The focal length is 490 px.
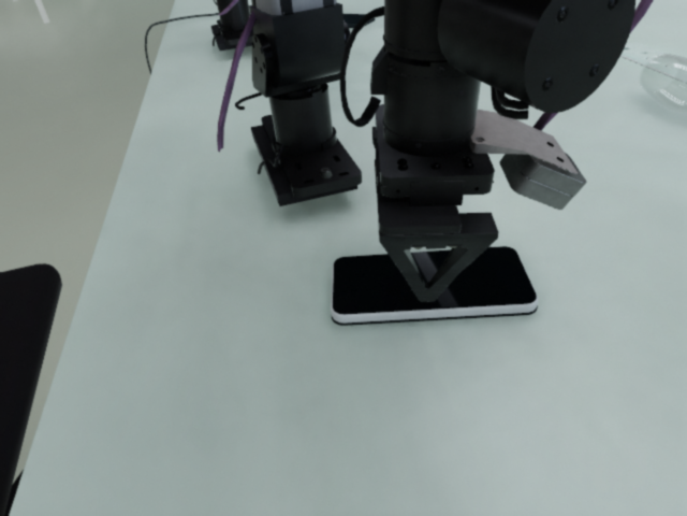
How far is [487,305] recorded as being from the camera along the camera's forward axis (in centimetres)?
35.4

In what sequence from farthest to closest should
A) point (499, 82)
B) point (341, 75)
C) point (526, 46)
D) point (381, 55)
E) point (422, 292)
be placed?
1. point (422, 292)
2. point (341, 75)
3. point (381, 55)
4. point (499, 82)
5. point (526, 46)

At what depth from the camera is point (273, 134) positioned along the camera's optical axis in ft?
1.86

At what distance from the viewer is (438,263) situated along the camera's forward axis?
1.297 feet

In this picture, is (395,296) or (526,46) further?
(395,296)

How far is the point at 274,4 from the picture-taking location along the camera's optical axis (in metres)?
0.41

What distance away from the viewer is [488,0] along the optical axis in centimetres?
20.1

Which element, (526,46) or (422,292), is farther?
(422,292)

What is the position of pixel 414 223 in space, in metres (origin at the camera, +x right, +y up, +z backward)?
(0.041, 0.020, -0.280)

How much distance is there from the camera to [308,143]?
0.51 meters

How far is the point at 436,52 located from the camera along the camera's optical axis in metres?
0.26

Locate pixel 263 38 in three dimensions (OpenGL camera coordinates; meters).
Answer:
(-0.071, 0.196, -0.440)

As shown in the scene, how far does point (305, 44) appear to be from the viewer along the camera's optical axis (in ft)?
1.43

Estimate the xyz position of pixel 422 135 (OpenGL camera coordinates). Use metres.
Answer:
(0.046, 0.071, -0.288)

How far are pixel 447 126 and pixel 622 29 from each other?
0.10m

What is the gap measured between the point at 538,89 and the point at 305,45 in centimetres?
28.7

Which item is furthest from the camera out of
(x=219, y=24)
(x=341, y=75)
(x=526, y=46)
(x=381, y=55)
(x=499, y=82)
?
(x=219, y=24)

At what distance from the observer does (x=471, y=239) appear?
28.3 centimetres

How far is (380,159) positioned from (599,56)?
12.6cm

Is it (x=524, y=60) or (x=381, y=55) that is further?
(x=381, y=55)

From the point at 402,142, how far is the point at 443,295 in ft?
0.41

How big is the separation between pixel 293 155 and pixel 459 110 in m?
0.27

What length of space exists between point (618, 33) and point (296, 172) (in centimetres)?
32.5
